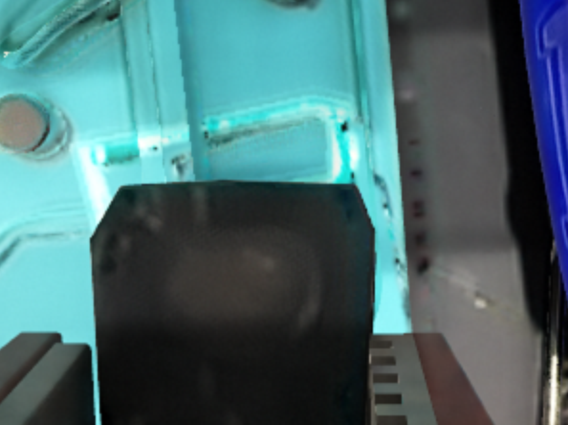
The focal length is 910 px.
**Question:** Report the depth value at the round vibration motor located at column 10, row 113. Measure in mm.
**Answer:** Approximately 154 millimeters.

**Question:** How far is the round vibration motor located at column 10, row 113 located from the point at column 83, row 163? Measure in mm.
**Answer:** Approximately 15 millimeters.

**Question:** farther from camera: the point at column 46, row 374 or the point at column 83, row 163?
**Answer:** The point at column 83, row 163.

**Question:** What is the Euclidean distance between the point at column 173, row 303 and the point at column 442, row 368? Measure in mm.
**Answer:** Approximately 24 millimeters.

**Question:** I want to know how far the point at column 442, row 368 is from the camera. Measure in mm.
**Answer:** Approximately 72 millimeters.

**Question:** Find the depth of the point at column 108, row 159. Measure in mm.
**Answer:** Approximately 161 millimeters.

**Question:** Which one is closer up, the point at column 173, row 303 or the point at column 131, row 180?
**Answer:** The point at column 173, row 303.

